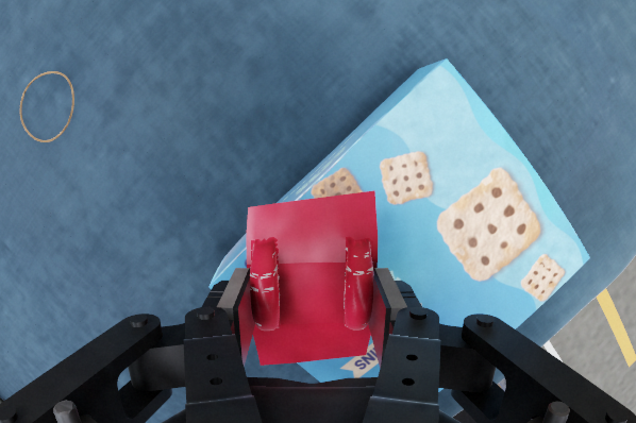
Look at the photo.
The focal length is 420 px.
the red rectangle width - 43mm
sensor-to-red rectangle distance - 161mm
